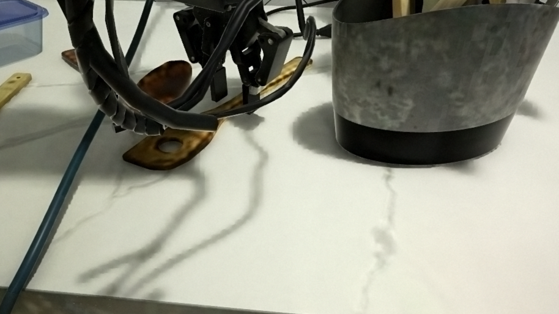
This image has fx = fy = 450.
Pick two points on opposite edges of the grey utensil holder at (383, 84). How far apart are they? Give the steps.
Actual size ≈ 18.7 cm
Edges: (331, 44), (522, 100)
Size in pixels = √((522 - 331)² + (100 - 44)²) = 199 px
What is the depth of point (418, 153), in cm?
41.2
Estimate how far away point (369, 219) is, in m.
0.36
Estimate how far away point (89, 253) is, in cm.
33.2
